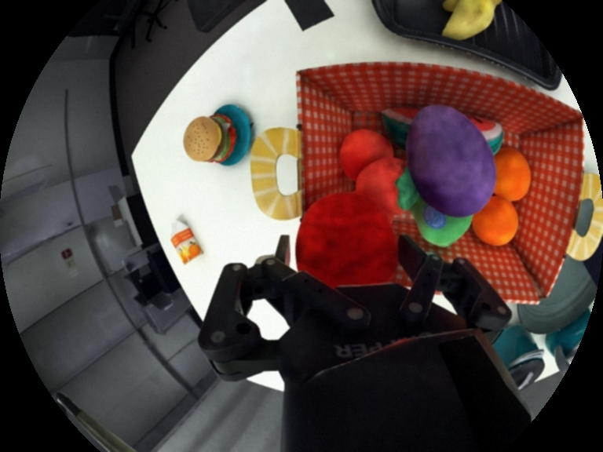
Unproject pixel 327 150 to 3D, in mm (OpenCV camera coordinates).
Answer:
(24, -70, 184)

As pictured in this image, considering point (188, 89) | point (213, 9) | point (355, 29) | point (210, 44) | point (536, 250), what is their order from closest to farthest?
point (536, 250) → point (355, 29) → point (213, 9) → point (188, 89) → point (210, 44)

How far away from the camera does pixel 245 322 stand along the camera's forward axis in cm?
7.1

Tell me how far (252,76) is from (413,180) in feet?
0.879

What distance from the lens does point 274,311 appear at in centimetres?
39.6

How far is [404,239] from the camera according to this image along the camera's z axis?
5.64 inches

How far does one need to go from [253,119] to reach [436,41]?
0.260 metres

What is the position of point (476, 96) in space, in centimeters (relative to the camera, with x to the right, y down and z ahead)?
(14.3, -10.6, 10.4)

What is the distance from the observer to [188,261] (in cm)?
40.3

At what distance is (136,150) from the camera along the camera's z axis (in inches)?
18.02

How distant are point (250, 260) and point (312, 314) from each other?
31.1 cm

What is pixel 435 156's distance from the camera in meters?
0.107

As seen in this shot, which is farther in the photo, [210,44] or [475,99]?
[210,44]

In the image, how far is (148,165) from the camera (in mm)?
443

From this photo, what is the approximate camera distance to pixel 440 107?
0.102 metres

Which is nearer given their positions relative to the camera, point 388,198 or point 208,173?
point 388,198

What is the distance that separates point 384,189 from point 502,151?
0.151 metres
